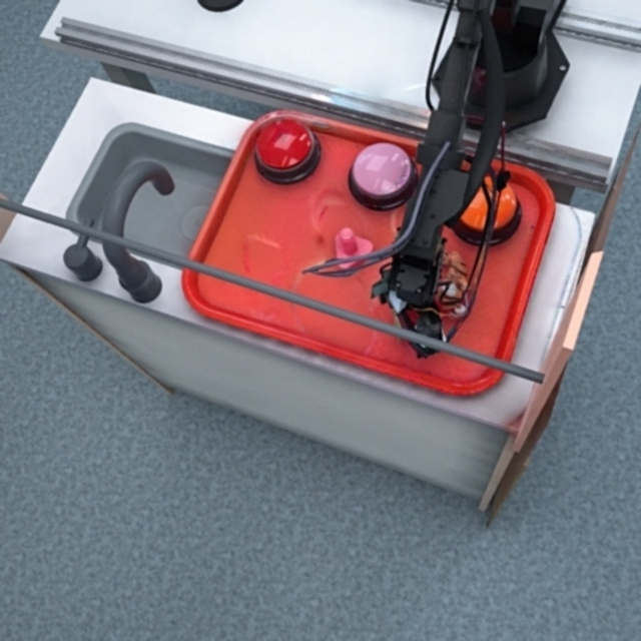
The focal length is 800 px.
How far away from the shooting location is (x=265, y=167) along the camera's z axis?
1.013m

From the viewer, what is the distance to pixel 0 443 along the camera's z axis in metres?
1.766

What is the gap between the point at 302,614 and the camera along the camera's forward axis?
5.117ft

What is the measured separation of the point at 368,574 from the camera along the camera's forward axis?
156.9 centimetres

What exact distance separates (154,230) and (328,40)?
1.164ft

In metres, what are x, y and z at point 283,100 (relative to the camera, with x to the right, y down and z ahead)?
(-0.049, -0.295, 1.072)

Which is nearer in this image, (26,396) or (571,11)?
(571,11)

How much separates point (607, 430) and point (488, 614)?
1.421 ft

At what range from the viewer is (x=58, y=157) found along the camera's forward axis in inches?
43.38

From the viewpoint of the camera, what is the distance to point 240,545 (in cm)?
162.1

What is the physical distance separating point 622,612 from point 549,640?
146mm

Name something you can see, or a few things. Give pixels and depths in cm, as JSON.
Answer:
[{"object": "tap handle", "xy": [88, 261], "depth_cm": 99.7}, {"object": "red button", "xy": [285, 151], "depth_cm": 100.2}, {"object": "pink button", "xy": [385, 167], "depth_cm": 97.3}]

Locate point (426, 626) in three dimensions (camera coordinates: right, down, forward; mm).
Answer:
(202, 584, 1523)

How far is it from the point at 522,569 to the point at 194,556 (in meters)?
0.650

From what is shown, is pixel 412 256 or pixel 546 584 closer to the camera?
pixel 412 256

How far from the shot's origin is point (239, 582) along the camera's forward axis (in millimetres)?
1596

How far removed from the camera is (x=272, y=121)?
1.056 metres

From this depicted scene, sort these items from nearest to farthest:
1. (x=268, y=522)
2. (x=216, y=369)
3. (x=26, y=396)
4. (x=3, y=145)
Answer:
(x=216, y=369) < (x=268, y=522) < (x=26, y=396) < (x=3, y=145)
